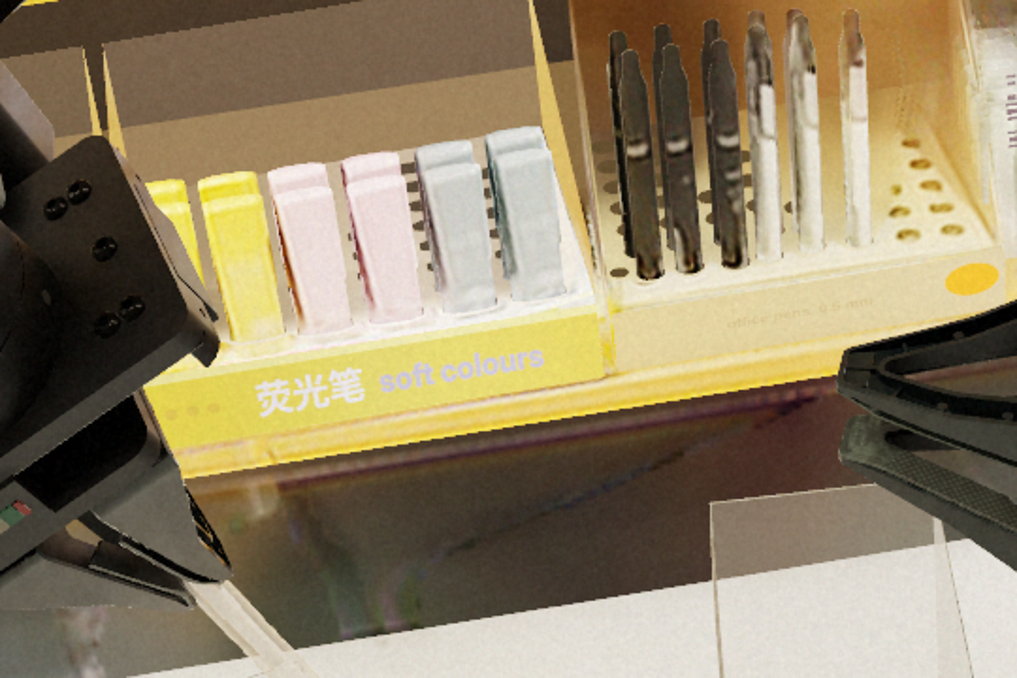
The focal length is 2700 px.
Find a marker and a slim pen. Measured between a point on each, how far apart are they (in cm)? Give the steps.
Marker: pixel (313, 209), depth ≈ 97.2 cm
Slim pen: pixel (741, 258), depth ≈ 102.1 cm
Offset in the image plane ≈ 15.8 cm
Depth offset = 102.1 − 97.2 = 4.9 cm
Straight-line distance = √(offset in the image plane² + depth offset²) = √(15.8² + 4.9²) = 16.5 cm
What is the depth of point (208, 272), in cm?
104.5
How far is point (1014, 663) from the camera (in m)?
1.045
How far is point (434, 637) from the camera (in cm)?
109.2
